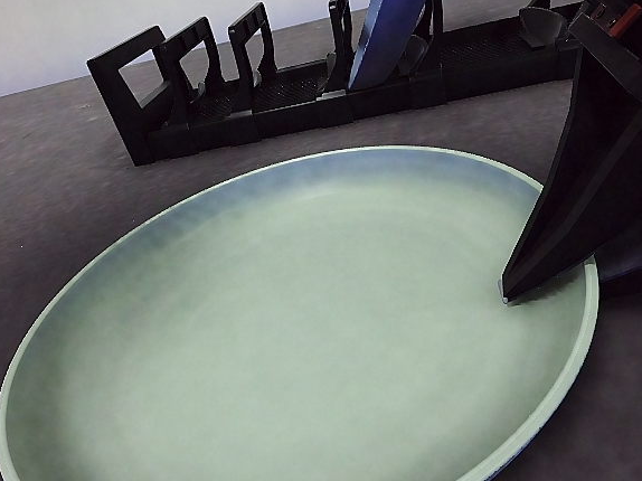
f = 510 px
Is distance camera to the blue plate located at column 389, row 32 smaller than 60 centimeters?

yep

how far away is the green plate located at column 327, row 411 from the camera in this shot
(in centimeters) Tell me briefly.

Estimated at 15.3 centimeters.

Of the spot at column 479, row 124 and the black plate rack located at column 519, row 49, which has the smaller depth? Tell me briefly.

Closer: the spot at column 479, row 124

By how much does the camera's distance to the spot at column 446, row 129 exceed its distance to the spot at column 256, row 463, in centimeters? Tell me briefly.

16.6 centimeters farther.

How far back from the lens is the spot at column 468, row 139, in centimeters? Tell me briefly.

Approximately 29.1 centimeters.

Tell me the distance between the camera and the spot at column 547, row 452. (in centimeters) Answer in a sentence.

I'd say 12.7 centimeters.

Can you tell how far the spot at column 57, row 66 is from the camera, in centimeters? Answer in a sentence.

I'd say 81.6 centimeters.

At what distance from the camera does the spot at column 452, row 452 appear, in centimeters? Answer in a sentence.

The camera is 12.9 centimeters from the spot at column 452, row 452.

